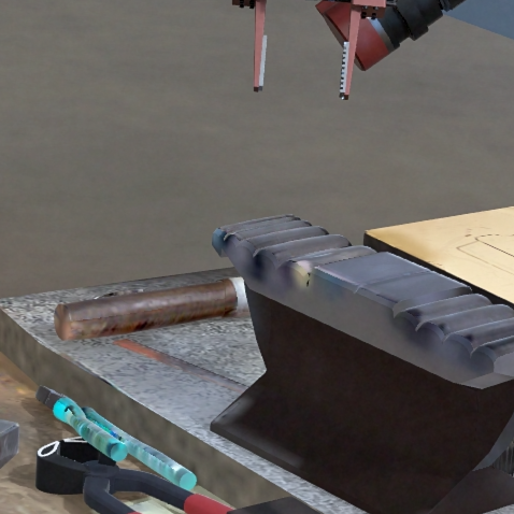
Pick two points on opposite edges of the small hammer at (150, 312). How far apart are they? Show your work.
Real size ~ 2.6 cm
Opposite edges: (148, 291), (153, 328)
Size in the image = sqrt((153 - 148)**2 + (328 - 291)**2) = 37 px
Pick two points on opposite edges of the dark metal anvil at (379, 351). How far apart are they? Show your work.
Real size ~ 15.1 cm
Opposite edges: (321, 489), (416, 264)
Size in the image = sqrt((416 - 321)**2 + (489 - 264)**2) = 244 px
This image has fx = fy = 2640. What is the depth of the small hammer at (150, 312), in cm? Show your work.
Depth = focal length * real size / size in the image = 2640 * 2.6 / 37 = 185.5 cm
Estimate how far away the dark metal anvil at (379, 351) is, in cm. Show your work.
Depth = focal length * real size / size in the image = 2640 * 15.1 / 244 = 163.4 cm
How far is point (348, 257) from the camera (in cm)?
166.2
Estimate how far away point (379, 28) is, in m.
2.252
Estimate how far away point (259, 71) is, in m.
2.038
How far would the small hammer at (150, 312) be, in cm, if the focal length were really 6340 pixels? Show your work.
Depth = focal length * real size / size in the image = 6340 * 2.6 / 37 = 445.5 cm
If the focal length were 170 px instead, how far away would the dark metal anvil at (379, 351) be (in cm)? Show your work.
Depth = focal length * real size / size in the image = 170 * 15.1 / 244 = 10.5 cm
